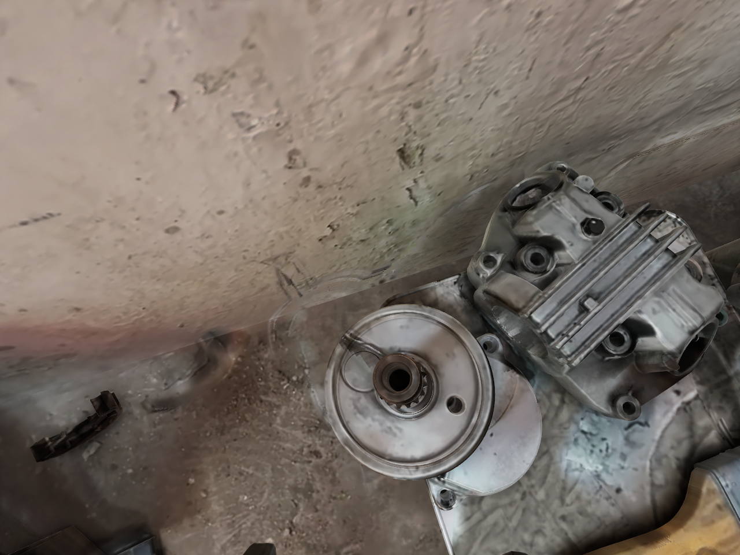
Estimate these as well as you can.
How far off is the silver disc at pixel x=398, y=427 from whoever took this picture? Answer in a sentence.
The silver disc at pixel x=398, y=427 sits about 234 millimetres away.
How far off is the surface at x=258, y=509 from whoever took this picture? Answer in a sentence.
The surface at x=258, y=509 sits about 510 millimetres away.
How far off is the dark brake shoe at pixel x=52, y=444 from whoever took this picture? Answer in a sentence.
The dark brake shoe at pixel x=52, y=444 sits about 500 millimetres away.
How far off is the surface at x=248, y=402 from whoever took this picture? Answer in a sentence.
The surface at x=248, y=402 sits about 542 millimetres away.
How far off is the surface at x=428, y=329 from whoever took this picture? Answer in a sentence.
The surface at x=428, y=329 sits about 247 millimetres away.
